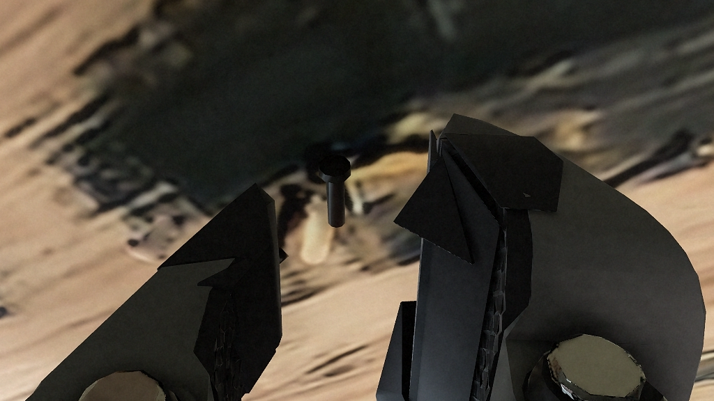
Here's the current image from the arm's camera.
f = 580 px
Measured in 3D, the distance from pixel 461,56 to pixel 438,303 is 4.4 centimeters.
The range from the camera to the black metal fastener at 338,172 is 11.0 centimeters.
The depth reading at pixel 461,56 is 10.0 centimeters.
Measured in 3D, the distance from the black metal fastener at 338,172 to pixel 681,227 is 7.9 centimeters.
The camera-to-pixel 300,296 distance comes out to 14.5 centimeters.
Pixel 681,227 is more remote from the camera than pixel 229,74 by 2.6 centimeters.
